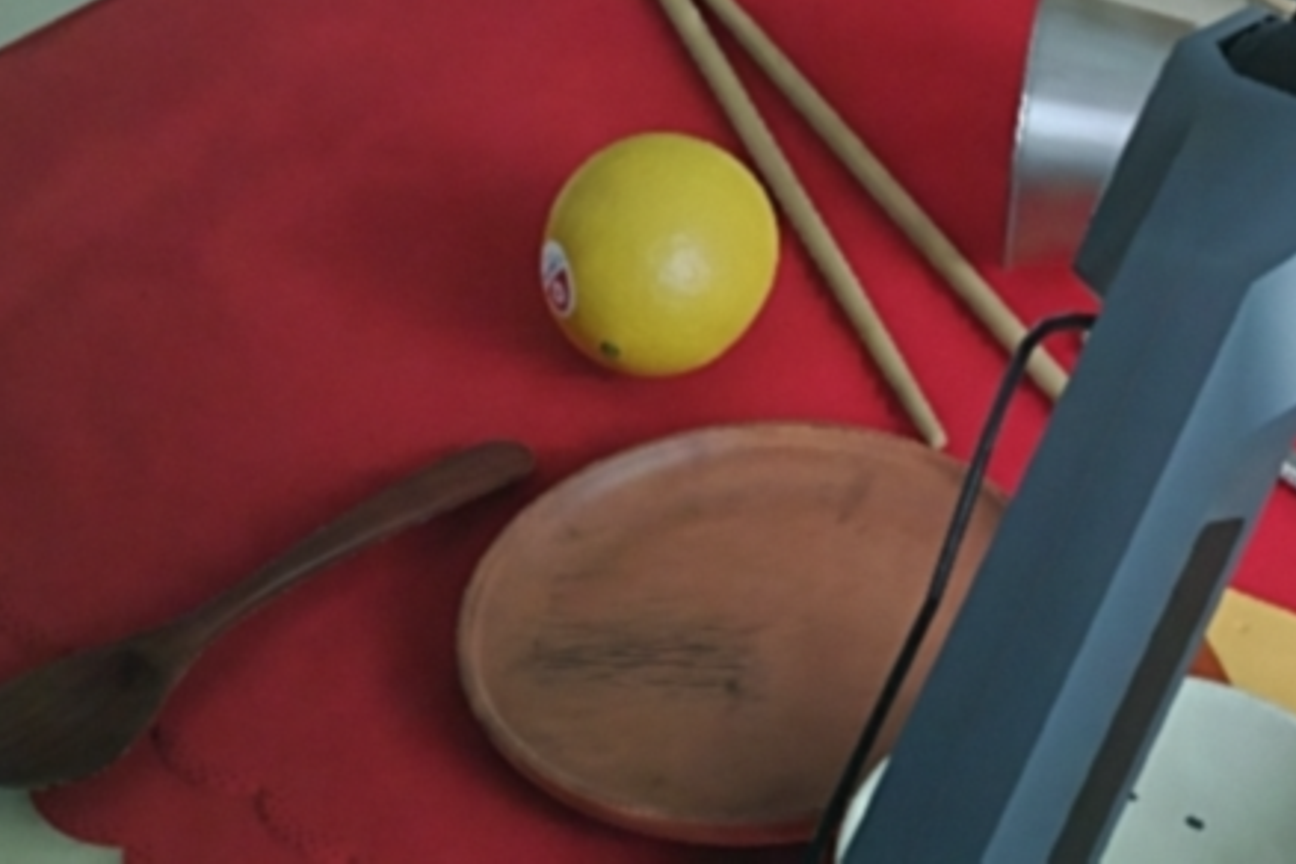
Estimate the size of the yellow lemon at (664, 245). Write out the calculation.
Actual span ≈ 6.1 cm
Opposite edges: (571, 339), (742, 168)
Span in the image = sqrt((742 - 571)^2 + (339 - 168)^2) = 242 px
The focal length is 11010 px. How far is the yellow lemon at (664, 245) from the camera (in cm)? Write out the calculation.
Distance from the camera = focal length * actual span / span in the image = 11010 * 6.1 / 242 = 277.5 cm
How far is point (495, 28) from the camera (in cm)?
291.6
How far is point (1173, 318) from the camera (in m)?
2.359
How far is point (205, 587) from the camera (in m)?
2.743
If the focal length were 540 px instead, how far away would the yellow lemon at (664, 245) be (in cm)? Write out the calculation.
Distance from the camera = focal length * actual span / span in the image = 540 * 6.1 / 242 = 13.6 cm
